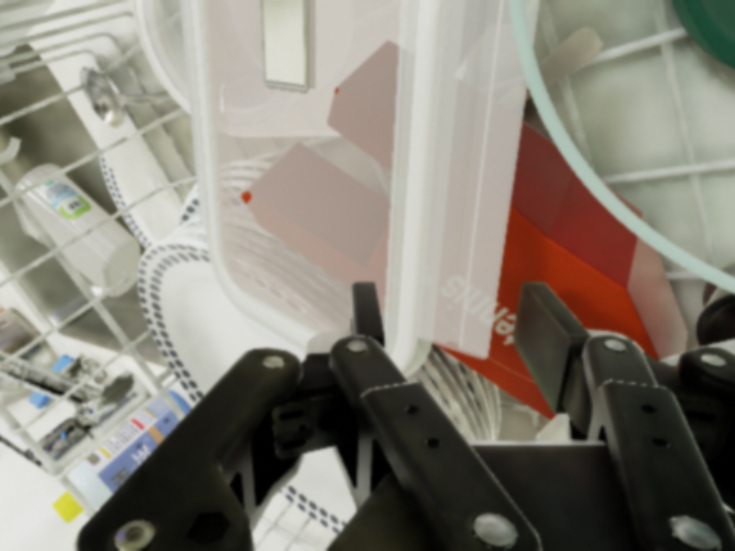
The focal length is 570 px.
Input: does the surface at 371,404 sit further than 200 mm away from the lens
A) Yes
B) No
Output: B)
Input: how far the surface at 532,230 from the steel spoon at 101,100
A) 1865 mm
B) 353 mm
C) 1071 mm
D) 615 mm
Output: B)
Input: Camera-to-steel spoon at 101,100 range?
A) 3266 mm
B) 1633 mm
C) 816 mm
D) 408 mm
Output: D)
Input: What's the distance to the surface at 343,409 from the camera position?
A) 563 mm
B) 121 mm
C) 261 mm
Output: B)
Input: Which has the larger depth value, the surface at 620,230 or the surface at 202,485?
A) the surface at 202,485
B) the surface at 620,230
Output: B)
Input: Do you think the surface at 256,355 or the surface at 532,230 is closer to the camera?
A) the surface at 256,355
B) the surface at 532,230
Output: A)
Input: Range to the surface at 718,306?
A) 331 mm
B) 197 mm
C) 558 mm
Output: B)
